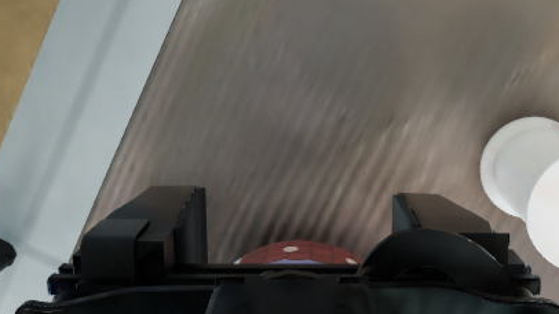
1. Given 0.3 m, is the surface at (125, 313) nearer the camera than that? Return a boolean.
True
2. Given 0.3 m, is the surface at (453, 54) nearer the camera than that? Return a boolean.
True
3. Given 0.1 m, is the surface at (273, 108) nearer the camera than that? Return a boolean.
False
4. Given 0.1 m, is the surface at (336, 127) nearer the camera than that? Return a boolean.
False
5. Given 0.08 m, is the surface at (183, 204) nearer the camera than that? Return a boolean.
False
6. Given 0.12 m, is the surface at (478, 212) nearer the camera than that? Return a boolean.
False
7. What's the distance to the surface at (303, 29) from the camera position? (Unit: metres) No need to be exact. Reply in plain English.
0.21 m.
8. Next, the distance between the surface at (303, 29) and the surface at (336, 127). (Unit: metres) No need to be exact. Reply in plain English.
They're about 0.03 m apart.
